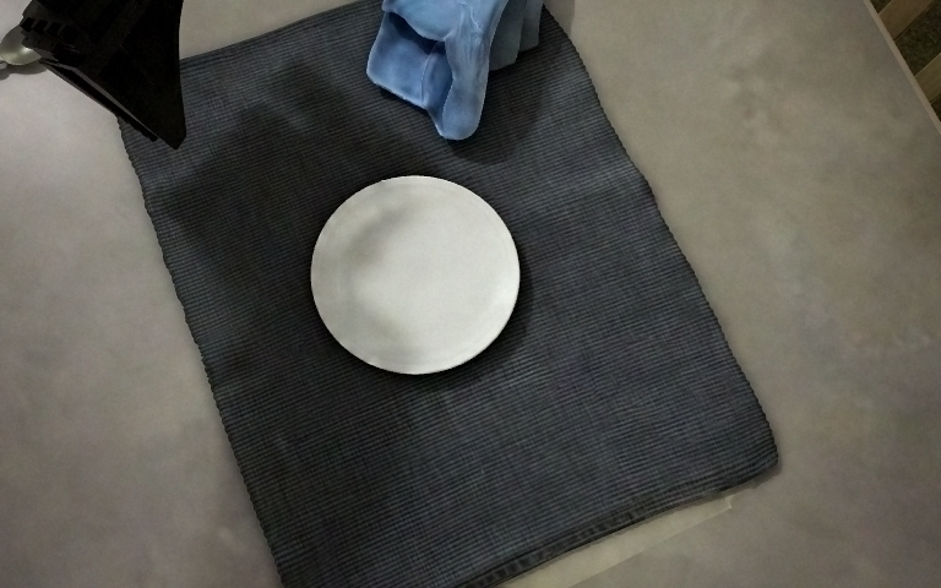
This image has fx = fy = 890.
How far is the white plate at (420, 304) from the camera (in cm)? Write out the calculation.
Real span ~ 14.0 cm
Edges: (311, 275), (519, 275)
Span in pixels = 519 - 311 = 208 px
Distance = focal length * real span / span in pixels = 890 * 14.0 / 208 = 59.9 cm
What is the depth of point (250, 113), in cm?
64.3
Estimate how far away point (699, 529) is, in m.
0.580
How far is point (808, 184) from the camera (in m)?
0.658
